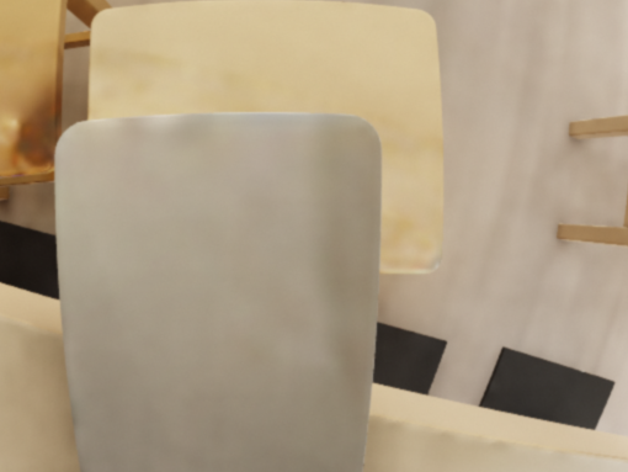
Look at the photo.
Query: If I'm looking through this camera, how far away is the spot at pixel x=349, y=425 (cm)?
Result: 7.5
Query: What depth does the camera see the spot at pixel x=315, y=369 at (cm)?
Result: 7.4
Query: Is the distance from the camera to the spot at pixel x=580, y=169 smaller than the distance from the camera to the spot at pixel x=105, y=402? (Y/N)
Result: N.
Query: Please give distance of the grey power bank at x=227, y=335 from the spot at pixel x=349, y=425. Answer in cm.
Result: 2.6
Query: How much distance separates the camera from the grey power bank at x=227, y=335 (cm)?
Result: 7.1
Query: Is the distance from the camera to the spot at pixel x=249, y=322 greater than the distance to the spot at pixel x=10, y=301? (Y/N)
Result: N.
Query: What's the z-distance of the spot at pixel x=234, y=462 from the camera (cm)?
Result: 7.3
